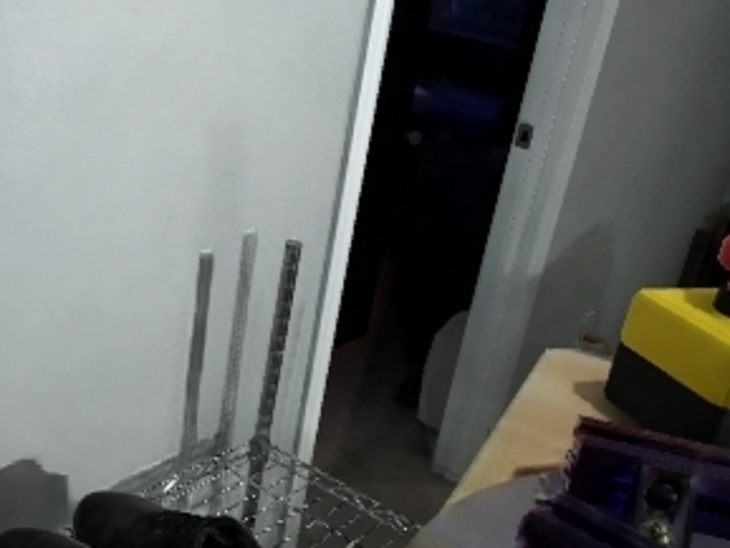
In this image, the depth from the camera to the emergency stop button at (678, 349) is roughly 38.6 centimetres.
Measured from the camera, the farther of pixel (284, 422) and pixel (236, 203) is pixel (284, 422).
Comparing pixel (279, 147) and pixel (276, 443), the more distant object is pixel (276, 443).
